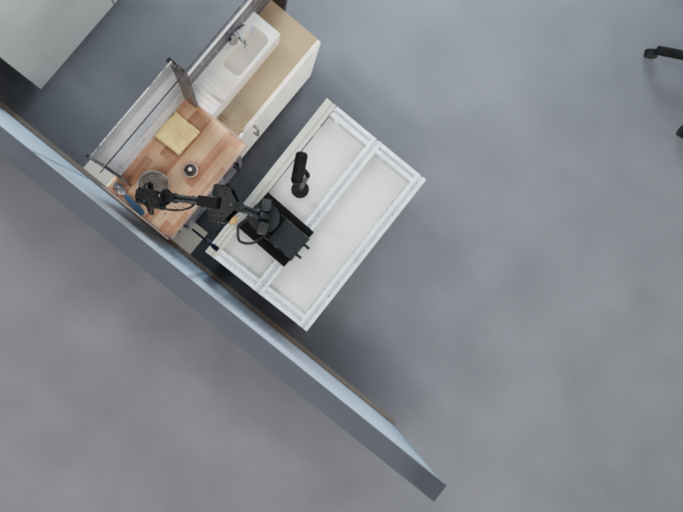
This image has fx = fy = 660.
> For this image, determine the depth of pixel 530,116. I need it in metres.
about 2.84 metres
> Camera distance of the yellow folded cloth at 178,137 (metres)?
about 2.13 metres
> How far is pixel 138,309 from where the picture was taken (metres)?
about 2.62 metres
